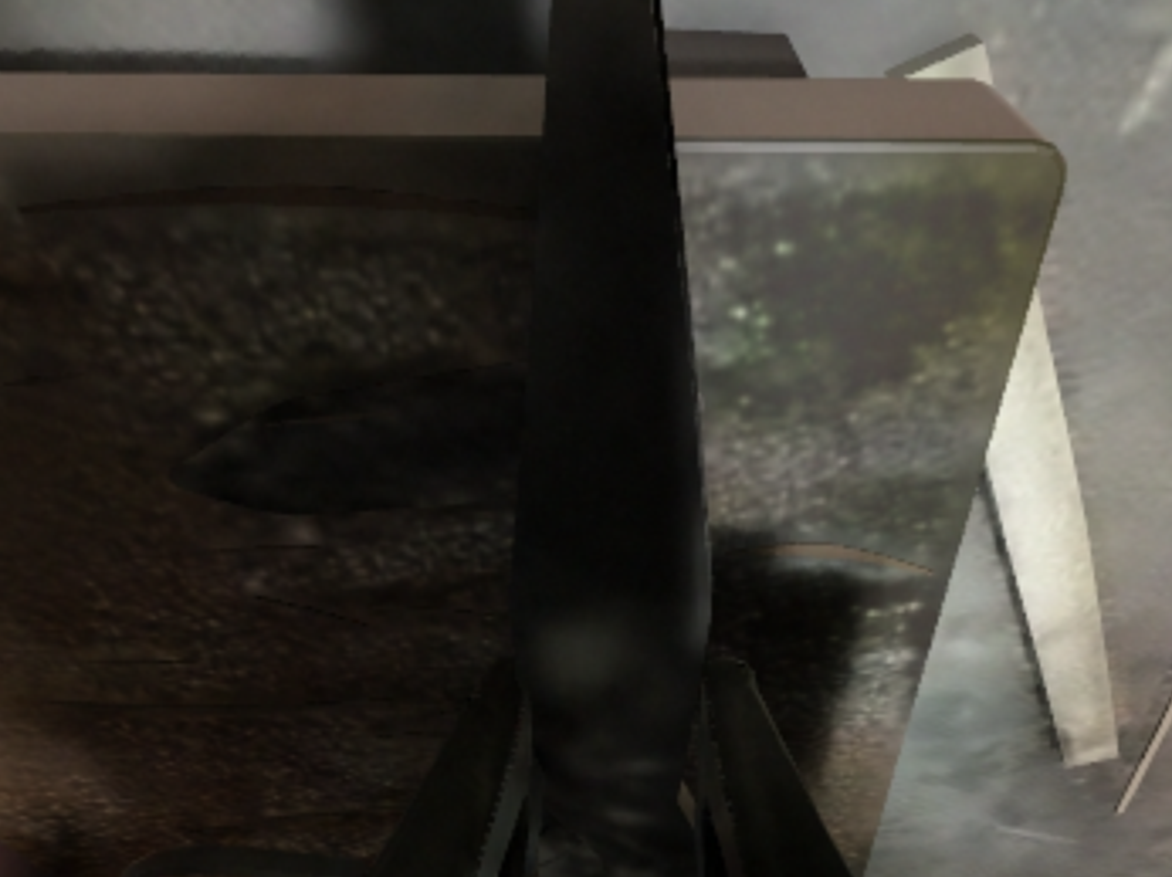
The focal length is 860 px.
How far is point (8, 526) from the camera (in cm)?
11.0
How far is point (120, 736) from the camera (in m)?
0.139
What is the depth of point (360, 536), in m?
0.111
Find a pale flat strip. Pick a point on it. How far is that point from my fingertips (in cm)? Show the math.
Where the fingertips would meet: pixel (618, 691), depth ≈ 10.1 cm
Pale flat strip: pixel (1024, 424), depth ≈ 21.2 cm
Ahead = object depth - fingertip depth = 21.2 - 10.1 = 11.1 cm
Right of the fingertips ≈ 9.6 cm
Down from the fingertips ≈ -3.5 cm
Straight-line distance = √(ahead² + right² + down²) = √(11.1² + 9.6² + (-3.5)²) = 15.1 cm
